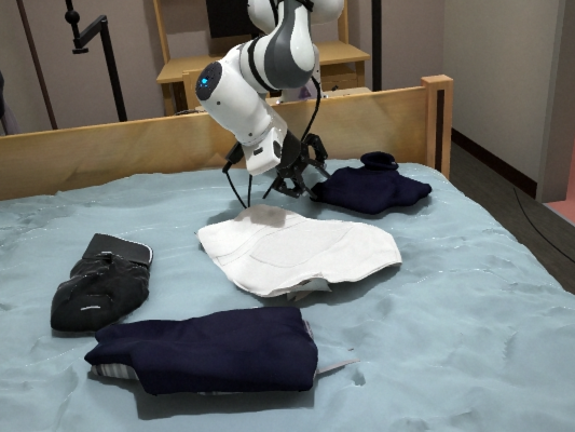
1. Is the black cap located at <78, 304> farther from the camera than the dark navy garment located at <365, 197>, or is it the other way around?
The dark navy garment is the more distant one.
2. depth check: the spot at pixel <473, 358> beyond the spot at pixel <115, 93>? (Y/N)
N
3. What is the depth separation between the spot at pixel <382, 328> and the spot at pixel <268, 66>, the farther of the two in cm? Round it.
The spot at pixel <268, 66> is 15 cm farther back.
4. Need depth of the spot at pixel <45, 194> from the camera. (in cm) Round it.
Looks like 134 cm.
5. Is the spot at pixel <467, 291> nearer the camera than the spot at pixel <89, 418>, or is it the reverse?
Should be the spot at pixel <89, 418>.
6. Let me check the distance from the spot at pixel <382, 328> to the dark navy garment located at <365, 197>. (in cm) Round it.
About 40 cm apart.
